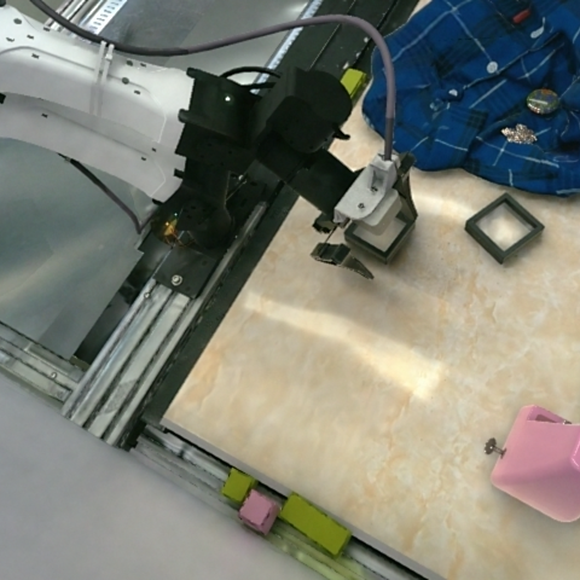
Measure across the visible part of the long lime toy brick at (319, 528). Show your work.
Physical size ≈ 7.9 cm
Edge pixels: (284, 503), (345, 546)
Size in the image = √((345 - 284)² + (546 - 503)²) = 75 px
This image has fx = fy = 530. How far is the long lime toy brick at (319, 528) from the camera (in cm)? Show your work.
Depth = focal length · physical size / size in the image = 530 · 7.9 / 75 = 55.8 cm
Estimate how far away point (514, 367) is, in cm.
62.4
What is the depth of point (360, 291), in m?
0.692
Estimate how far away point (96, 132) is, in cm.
55.1
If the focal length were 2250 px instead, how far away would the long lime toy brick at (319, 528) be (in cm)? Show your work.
Depth = focal length · physical size / size in the image = 2250 · 7.9 / 75 = 237.0 cm
